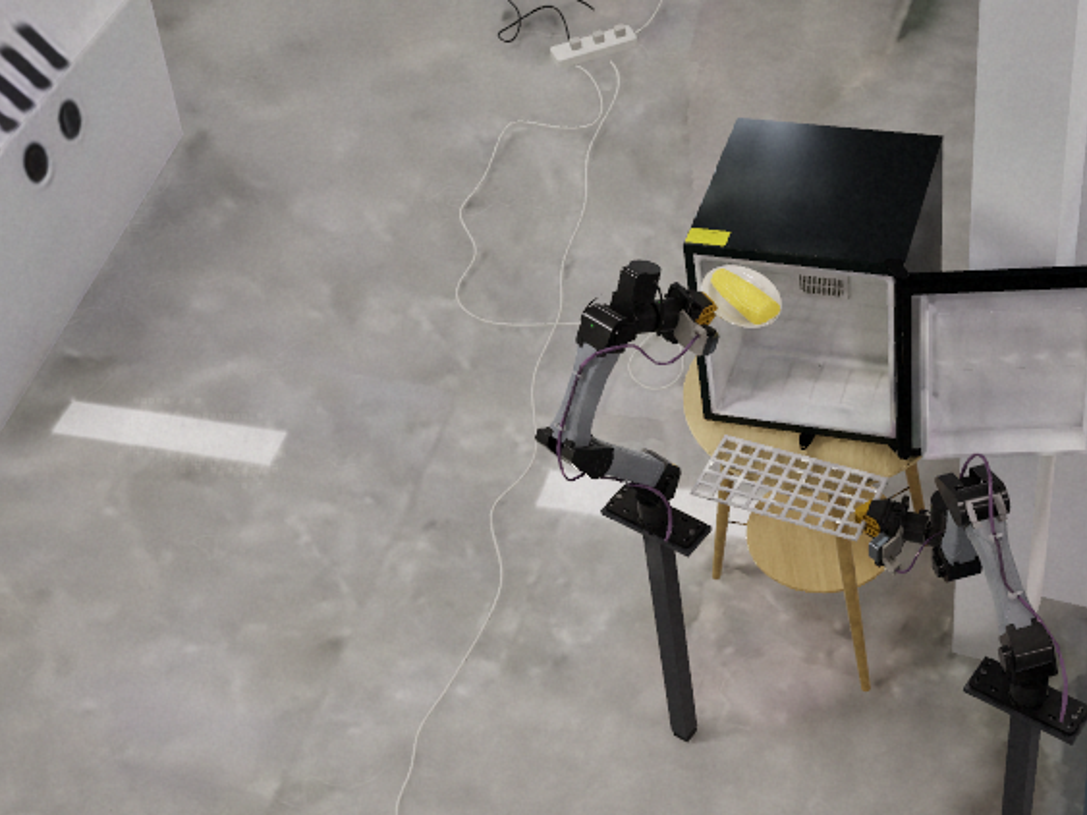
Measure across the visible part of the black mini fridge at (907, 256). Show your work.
Physical span ≈ 61.9 cm
Opposite edges: (890, 449), (919, 133)
Span in the image = √((919 - 890)² + (449 - 133)²) = 317 px
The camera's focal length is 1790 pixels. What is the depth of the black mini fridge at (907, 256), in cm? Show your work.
Distance from the camera = focal length · physical span / span in the image = 1790 · 61.9 / 317 = 349.5 cm
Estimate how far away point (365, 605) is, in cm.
432.4
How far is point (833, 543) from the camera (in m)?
3.987
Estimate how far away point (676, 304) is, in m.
3.130
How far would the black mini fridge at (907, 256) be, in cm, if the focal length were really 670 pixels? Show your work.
Distance from the camera = focal length · physical span / span in the image = 670 · 61.9 / 317 = 130.8 cm
